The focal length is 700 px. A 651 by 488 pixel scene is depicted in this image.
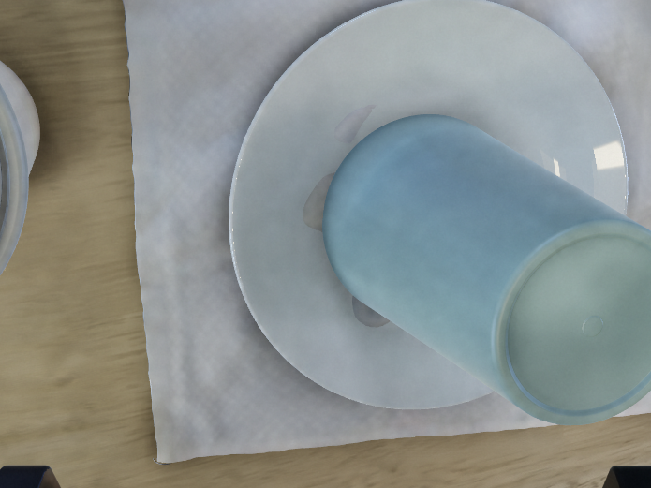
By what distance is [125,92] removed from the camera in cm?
26.5

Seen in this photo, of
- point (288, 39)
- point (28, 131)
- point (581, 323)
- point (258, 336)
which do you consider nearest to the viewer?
point (581, 323)

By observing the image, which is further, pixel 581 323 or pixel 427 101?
pixel 427 101

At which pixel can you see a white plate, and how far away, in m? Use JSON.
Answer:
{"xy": [515, 60], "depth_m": 0.280}

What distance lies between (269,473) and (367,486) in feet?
0.16

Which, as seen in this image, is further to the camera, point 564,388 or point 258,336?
point 258,336

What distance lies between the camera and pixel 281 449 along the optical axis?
0.31m

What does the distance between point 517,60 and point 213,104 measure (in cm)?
12.3

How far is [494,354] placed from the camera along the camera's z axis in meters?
0.17

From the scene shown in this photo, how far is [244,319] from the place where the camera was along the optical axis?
29.4cm

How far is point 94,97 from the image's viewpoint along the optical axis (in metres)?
0.26

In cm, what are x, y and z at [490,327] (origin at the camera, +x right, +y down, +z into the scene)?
(4.1, 2.1, 17.1)

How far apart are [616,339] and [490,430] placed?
6.66 inches

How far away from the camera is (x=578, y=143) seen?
11.62 inches

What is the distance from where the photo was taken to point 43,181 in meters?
0.27

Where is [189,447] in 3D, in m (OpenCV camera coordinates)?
(-0.059, 0.088, 0.303)

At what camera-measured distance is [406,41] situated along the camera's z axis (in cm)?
26.8

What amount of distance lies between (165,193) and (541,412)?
0.17 m
